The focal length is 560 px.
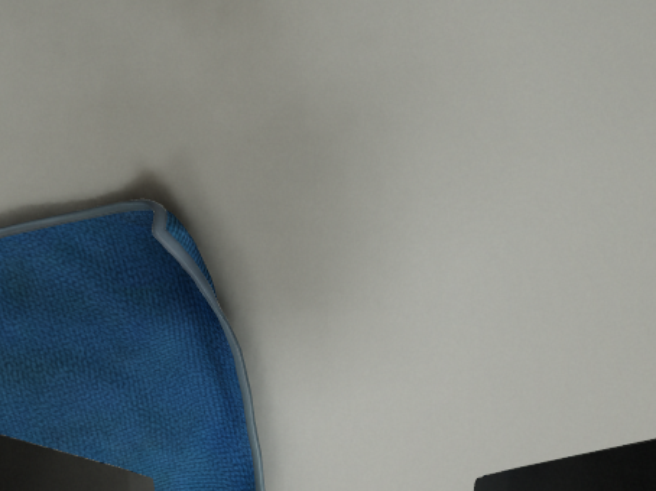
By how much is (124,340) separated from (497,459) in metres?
0.158

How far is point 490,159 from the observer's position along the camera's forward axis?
0.215m

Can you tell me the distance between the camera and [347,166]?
20.6cm

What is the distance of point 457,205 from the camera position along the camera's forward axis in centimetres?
21.5

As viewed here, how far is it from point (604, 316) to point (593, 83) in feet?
0.297

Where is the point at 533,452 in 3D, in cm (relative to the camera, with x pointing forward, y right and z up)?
(23.5, 8.5, -8.7)

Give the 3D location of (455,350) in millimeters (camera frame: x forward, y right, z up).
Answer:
(223, 50, -42)

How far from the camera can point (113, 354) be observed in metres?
0.198

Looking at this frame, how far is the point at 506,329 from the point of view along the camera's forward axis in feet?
0.740

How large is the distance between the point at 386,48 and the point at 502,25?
0.043 meters

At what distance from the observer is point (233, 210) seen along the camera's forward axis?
0.661 feet

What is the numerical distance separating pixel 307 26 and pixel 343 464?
166mm

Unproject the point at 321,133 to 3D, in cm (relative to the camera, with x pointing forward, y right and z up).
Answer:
(20.3, -0.3, 4.0)

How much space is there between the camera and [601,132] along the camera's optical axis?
0.221 metres

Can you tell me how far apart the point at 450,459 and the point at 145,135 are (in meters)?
0.174

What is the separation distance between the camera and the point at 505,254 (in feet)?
0.726

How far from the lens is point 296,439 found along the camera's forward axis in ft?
0.713

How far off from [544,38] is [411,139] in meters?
0.060
